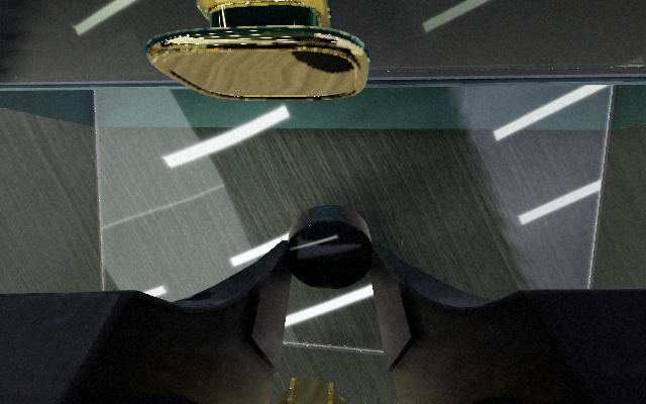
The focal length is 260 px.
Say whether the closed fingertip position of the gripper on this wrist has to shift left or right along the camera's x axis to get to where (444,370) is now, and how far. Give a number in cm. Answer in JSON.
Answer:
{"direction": "right", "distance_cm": 2.4}

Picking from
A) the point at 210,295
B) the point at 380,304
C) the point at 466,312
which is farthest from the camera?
the point at 380,304

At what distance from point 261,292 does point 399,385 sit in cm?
6.6

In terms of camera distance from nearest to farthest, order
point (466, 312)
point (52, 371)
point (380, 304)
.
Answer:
point (52, 371) → point (466, 312) → point (380, 304)

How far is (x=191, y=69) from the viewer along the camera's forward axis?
1.90 inches

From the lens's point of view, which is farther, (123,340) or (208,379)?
(208,379)

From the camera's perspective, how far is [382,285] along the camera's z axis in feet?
0.37

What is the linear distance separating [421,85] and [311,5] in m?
0.06

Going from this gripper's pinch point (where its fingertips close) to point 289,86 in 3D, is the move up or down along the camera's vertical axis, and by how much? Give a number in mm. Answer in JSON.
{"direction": "up", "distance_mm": 44}

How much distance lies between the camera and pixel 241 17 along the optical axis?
0.04 metres

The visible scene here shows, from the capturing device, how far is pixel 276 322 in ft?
0.35

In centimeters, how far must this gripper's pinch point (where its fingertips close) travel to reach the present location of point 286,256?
2.7

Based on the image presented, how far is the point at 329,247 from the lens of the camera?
5.12 inches

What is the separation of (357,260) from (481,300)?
7.3 centimetres

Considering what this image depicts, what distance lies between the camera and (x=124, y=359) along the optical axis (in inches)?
1.30

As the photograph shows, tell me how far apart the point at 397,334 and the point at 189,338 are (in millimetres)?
69

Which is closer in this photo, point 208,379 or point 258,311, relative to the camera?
point 208,379

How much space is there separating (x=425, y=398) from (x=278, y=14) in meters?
0.10

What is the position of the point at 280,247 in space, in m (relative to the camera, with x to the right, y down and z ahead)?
(-0.021, 0.022, 0.127)

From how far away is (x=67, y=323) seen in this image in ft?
0.10

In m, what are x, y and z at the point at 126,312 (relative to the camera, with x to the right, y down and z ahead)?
(-0.025, 0.014, 0.033)

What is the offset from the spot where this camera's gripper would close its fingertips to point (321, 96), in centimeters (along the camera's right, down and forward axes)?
(-0.4, -4.4, -8.0)

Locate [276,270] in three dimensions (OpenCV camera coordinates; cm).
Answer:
(-1.9, 2.7, 10.5)

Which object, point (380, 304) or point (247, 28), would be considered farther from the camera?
point (380, 304)

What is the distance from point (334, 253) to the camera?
0.13 meters

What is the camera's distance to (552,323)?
0.098 ft
